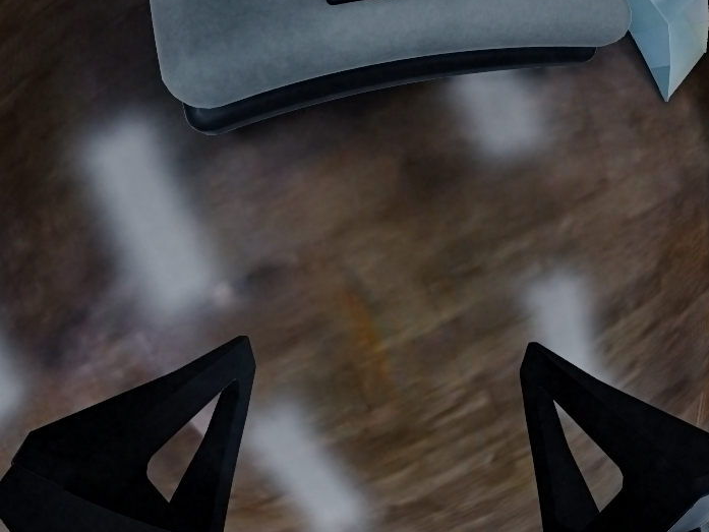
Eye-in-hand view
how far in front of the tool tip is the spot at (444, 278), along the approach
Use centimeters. ~33.4 cm
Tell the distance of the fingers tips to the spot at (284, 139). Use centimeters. ~36.2 cm
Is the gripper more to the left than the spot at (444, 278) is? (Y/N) Y
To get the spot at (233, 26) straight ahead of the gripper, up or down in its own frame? Up
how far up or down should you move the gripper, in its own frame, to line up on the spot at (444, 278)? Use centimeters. Down: 16.4 cm
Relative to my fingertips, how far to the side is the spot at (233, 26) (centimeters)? Left: 11.1 cm
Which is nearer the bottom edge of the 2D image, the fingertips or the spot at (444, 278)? The fingertips
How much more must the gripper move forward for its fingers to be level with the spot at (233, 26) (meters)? ~0.174 m
